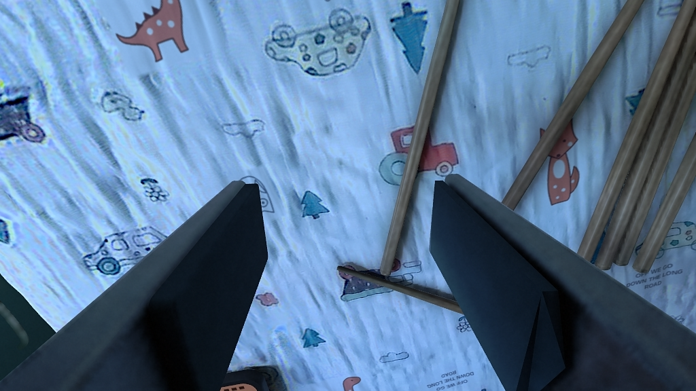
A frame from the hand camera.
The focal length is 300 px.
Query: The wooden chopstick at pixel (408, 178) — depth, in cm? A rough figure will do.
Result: 17 centimetres
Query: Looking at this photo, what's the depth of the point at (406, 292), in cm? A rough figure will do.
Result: 20 centimetres
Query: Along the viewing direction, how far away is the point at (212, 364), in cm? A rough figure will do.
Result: 5 centimetres
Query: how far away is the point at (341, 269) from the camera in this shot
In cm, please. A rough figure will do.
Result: 20 centimetres
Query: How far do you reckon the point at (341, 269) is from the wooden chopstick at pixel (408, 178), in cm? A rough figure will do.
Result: 7 centimetres
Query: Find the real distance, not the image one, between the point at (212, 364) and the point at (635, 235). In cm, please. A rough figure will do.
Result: 25 centimetres
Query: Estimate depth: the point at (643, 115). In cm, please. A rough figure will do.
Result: 17 centimetres
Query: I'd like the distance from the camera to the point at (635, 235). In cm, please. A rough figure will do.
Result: 20 centimetres
